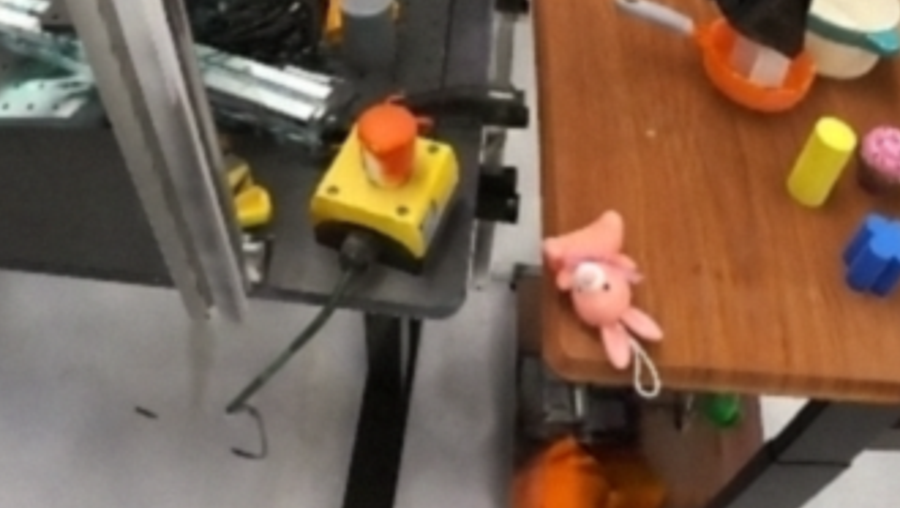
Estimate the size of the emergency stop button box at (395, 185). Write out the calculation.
Physical span ≈ 10.1 cm
Edge pixels: (348, 267), (423, 139)
Span in pixels = √((423 - 348)² + (267 - 139)²) = 148 px
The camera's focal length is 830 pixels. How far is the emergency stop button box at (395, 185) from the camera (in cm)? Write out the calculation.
Distance = focal length × physical span / span in pixels = 830 × 10.1 / 148 = 56.6 cm
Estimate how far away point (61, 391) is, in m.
1.33
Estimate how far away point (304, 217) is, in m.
0.59
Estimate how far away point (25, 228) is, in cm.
60.6
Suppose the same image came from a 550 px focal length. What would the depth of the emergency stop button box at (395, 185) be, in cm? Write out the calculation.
Distance = focal length × physical span / span in pixels = 550 × 10.1 / 148 = 37.5 cm
